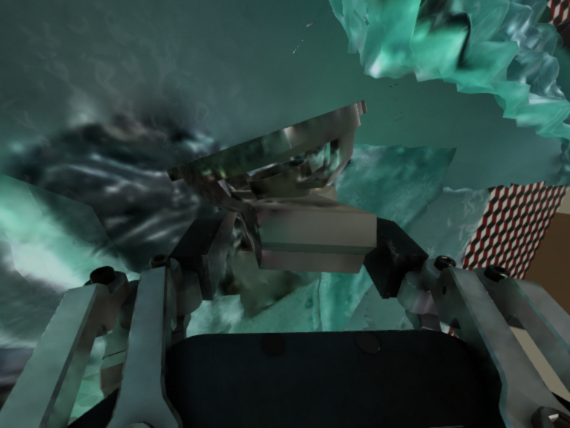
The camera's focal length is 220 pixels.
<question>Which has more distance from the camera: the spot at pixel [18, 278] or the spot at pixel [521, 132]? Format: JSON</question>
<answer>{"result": "spot at pixel [521, 132]"}</answer>
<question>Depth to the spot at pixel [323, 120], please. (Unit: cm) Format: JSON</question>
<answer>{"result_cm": 7.4}</answer>
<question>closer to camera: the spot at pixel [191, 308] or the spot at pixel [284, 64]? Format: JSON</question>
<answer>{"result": "spot at pixel [191, 308]"}</answer>
